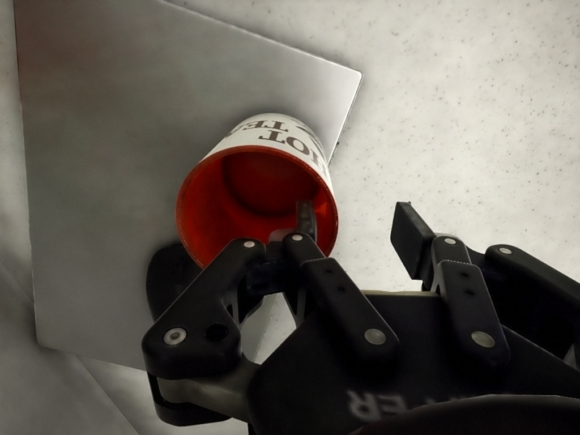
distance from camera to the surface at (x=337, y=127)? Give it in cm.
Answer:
23.3 centimeters.
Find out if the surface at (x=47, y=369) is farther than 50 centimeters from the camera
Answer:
No.
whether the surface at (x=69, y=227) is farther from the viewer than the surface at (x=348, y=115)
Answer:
Yes.
